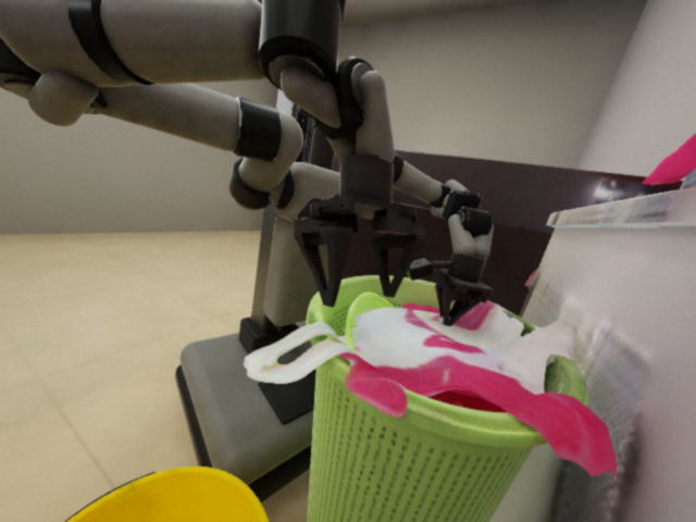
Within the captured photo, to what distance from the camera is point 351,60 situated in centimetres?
21.0

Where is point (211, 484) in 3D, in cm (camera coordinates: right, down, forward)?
(-23.0, 37.7, 41.3)

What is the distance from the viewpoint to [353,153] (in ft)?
0.83

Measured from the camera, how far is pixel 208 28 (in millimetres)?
185

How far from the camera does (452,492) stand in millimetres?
258

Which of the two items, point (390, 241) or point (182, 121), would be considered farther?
point (182, 121)

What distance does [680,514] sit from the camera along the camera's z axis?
165 millimetres

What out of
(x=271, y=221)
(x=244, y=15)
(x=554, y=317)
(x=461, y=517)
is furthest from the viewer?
(x=271, y=221)

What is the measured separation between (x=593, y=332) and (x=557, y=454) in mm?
212

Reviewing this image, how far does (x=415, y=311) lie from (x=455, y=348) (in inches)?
5.89

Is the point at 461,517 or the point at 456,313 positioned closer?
the point at 461,517

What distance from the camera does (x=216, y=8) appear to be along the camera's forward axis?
0.18m

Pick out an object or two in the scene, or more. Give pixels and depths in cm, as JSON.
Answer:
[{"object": "green basket component", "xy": [364, 302], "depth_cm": 49.9}, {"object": "pink white garment", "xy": [492, 338], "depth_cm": 45.9}, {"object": "pale garment", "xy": [539, 357], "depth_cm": 36.0}]

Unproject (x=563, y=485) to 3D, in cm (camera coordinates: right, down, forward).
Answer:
(25.2, 26.2, 28.6)

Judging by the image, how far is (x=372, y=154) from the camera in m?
0.23

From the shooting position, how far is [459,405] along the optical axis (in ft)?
0.80

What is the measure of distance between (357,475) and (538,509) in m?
0.24

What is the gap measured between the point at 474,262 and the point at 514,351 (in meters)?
0.16
